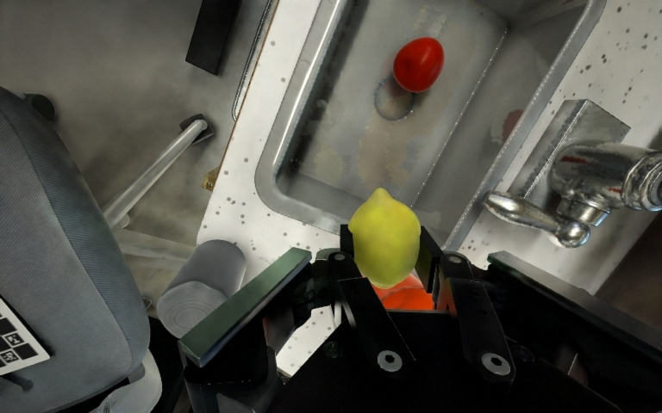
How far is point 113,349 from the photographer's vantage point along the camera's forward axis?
0.370 meters

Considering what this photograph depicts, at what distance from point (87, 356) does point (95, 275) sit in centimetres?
12.7

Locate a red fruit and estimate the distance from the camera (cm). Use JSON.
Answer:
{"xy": [418, 70], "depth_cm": 22.2}

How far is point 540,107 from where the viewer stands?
216mm

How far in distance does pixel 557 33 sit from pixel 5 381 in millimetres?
694

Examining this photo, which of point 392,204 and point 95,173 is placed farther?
point 95,173

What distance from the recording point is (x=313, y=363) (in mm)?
74

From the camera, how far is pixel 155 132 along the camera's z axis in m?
0.694

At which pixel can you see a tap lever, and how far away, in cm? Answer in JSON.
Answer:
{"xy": [524, 212], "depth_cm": 20.1}

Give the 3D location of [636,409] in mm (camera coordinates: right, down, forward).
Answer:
(73, 49, 66)

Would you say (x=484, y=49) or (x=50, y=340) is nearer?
(x=484, y=49)

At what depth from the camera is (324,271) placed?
0.120m

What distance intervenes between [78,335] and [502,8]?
0.593 metres

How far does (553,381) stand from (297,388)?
0.063 m

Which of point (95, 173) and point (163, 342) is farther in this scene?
point (163, 342)

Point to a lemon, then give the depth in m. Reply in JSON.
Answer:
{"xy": [394, 259], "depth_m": 0.139}

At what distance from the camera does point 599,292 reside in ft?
0.933

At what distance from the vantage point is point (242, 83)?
30.1 cm

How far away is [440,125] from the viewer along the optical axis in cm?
27.9

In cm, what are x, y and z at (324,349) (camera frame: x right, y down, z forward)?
(-0.2, 4.1, 7.9)
